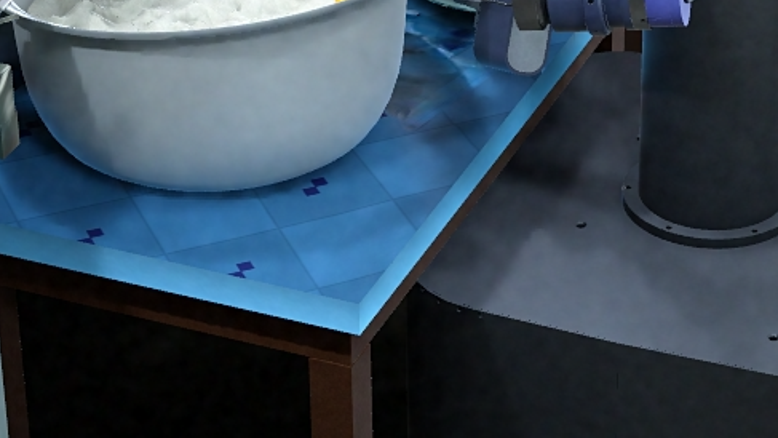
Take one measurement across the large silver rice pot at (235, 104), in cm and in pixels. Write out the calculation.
Real size ≈ 37.8 cm
Opposite edges: (19, 57), (405, 22)
Size in pixels = sqrt((405 - 19)^2 + (57 - 22)^2) = 388 px
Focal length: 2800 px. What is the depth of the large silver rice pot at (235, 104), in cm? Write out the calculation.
Distance = focal length * real size / size in pixels = 2800 * 37.8 / 388 = 272.8 cm
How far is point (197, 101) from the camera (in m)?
2.663
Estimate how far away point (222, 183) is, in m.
2.732
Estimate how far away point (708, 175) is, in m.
2.900
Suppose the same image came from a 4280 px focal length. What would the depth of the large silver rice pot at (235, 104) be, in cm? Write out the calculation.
Distance = focal length * real size / size in pixels = 4280 * 37.8 / 388 = 417.0 cm
